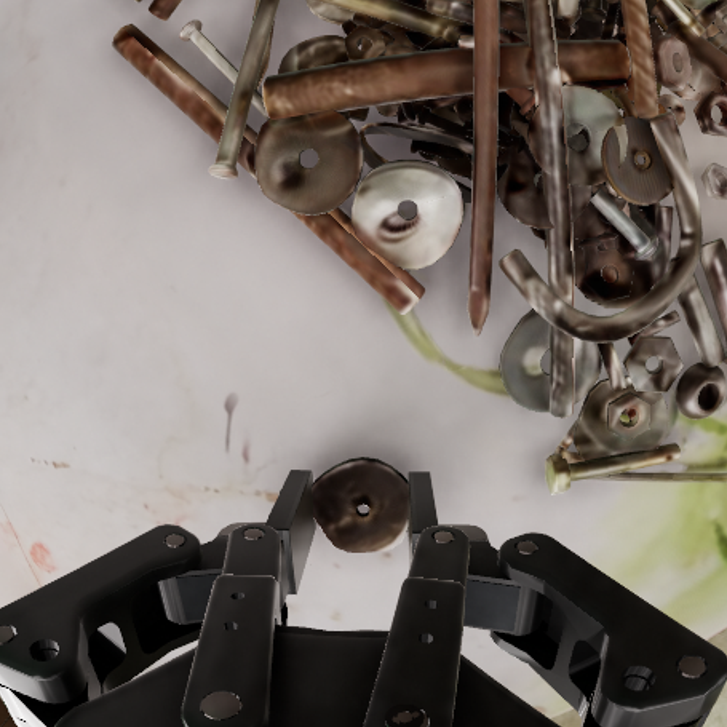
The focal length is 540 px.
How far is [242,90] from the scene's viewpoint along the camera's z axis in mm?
132

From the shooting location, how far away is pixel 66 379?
0.573 ft

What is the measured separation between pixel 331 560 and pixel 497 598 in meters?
0.085

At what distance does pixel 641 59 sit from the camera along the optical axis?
120 mm

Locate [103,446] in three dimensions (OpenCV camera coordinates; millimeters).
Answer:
(-95, 32, 179)

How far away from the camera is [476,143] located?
5.07 inches

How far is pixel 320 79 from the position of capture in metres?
0.129

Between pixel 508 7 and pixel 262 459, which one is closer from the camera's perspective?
pixel 508 7

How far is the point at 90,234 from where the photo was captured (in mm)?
162

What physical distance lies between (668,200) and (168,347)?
170mm

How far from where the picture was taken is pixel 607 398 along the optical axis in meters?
0.157

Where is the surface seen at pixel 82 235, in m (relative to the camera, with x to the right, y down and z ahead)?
(-0.097, -0.042, 0.163)

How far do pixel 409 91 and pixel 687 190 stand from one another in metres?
0.085

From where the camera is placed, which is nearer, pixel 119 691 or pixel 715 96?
pixel 119 691

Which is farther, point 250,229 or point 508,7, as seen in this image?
point 250,229

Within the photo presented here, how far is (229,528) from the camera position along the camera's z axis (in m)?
0.133

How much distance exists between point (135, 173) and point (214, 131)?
34 mm
